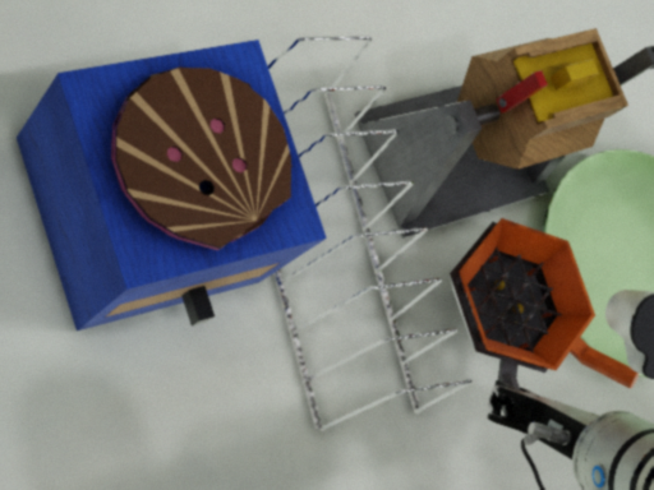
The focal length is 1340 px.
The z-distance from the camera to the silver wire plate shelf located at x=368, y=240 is 1008 mm.
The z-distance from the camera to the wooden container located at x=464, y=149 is 948 mm.
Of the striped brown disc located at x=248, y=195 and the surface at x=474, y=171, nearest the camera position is the striped brown disc located at x=248, y=195.
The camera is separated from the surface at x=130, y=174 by 802 mm.
